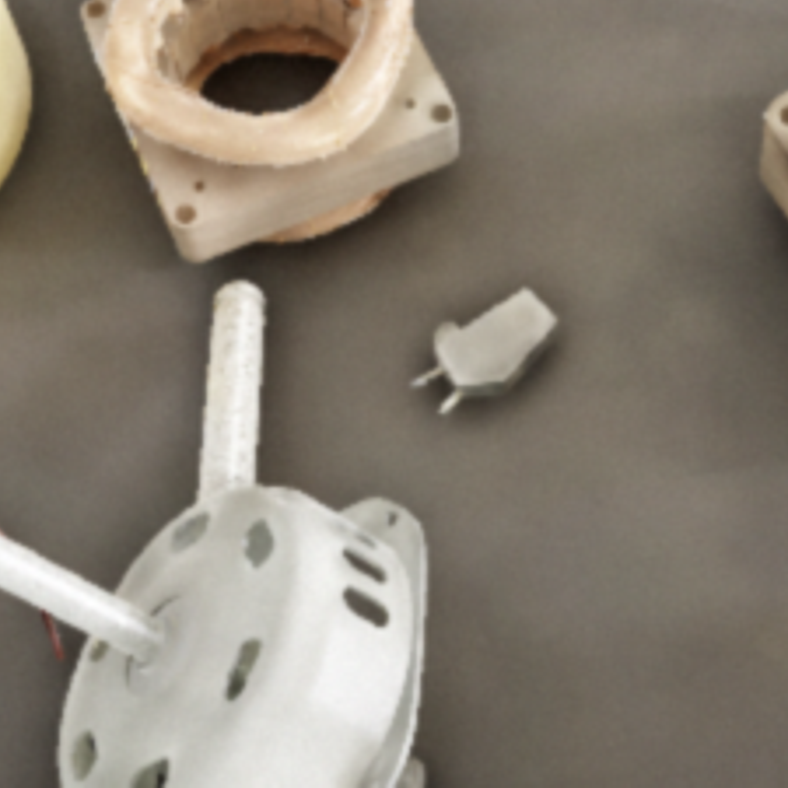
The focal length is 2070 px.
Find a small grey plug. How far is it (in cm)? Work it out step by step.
Location: (485, 362)
Endpoints: (448, 384), (535, 298)
Apparent span = √((535 - 448)² + (384 - 298)²) = 122 px
Real span ≈ 2.9 cm
Depth = focal length × real span / apparent span = 2070 × 2.9 / 122 = 49.2 cm
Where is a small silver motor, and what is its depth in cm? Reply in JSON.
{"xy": [173, 677], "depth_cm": 38.0}
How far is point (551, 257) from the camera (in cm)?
48.3
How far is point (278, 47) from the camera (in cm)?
51.1
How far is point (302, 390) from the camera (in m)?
0.470
